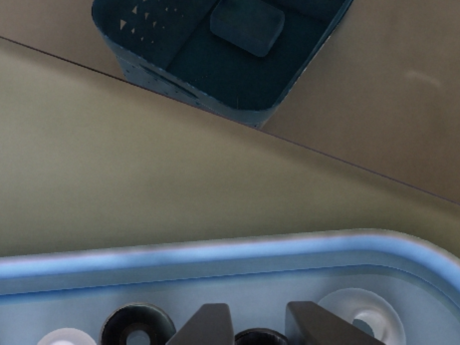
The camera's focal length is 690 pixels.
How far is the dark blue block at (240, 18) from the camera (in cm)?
105.5
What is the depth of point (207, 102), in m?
0.794
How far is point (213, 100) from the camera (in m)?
0.774
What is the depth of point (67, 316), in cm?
13.0
